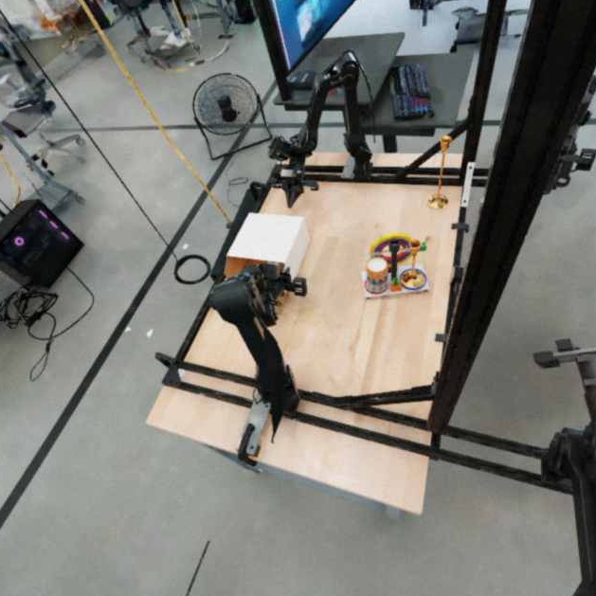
### Tell me which of pixel (305, 348) and the keyboard near (404, 99) sits nearer to the lens.
pixel (305, 348)

### What's the camera depth reading for the orange candle near (376, 266), in meters?
1.02

### Give me the range from the camera to pixel (478, 503). Use meters.
1.44

### nearer the camera? pixel (175, 566) or pixel (346, 232)
pixel (346, 232)

### What's the range from the camera to pixel (321, 493), in meters?
1.58

